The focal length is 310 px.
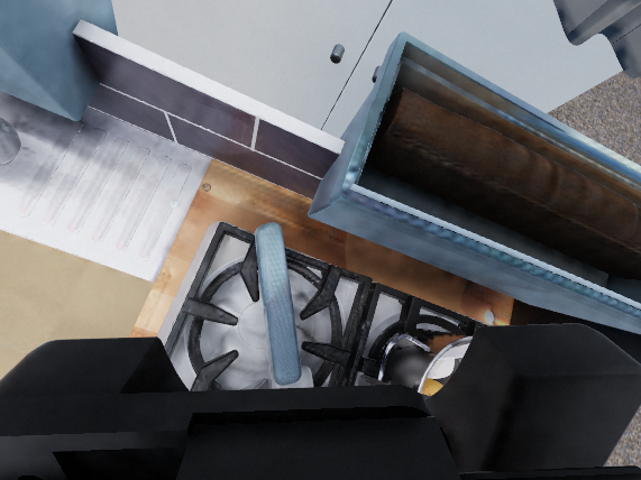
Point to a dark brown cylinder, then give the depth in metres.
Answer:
(514, 182), 0.160 metres

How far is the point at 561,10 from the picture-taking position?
0.079 m

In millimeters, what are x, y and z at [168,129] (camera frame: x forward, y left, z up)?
(239, 120, 88)

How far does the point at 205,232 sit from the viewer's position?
248 millimetres

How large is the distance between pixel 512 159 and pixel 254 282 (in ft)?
0.580

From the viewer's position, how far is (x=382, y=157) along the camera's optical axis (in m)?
0.166

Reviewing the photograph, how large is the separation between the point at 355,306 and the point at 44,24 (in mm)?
255

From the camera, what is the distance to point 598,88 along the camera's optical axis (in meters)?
1.241

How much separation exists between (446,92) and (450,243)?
8.1 centimetres

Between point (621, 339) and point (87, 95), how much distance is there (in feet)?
1.328

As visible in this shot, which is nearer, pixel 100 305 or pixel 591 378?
pixel 591 378

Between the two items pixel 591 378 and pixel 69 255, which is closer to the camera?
pixel 591 378

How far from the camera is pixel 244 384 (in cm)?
23.9

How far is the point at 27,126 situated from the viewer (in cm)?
23.2

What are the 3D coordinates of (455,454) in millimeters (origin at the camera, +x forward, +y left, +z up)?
(63, -26, -42)

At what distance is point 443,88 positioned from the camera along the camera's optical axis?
6.03 inches

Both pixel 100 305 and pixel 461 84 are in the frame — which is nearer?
pixel 461 84

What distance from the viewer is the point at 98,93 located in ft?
0.718
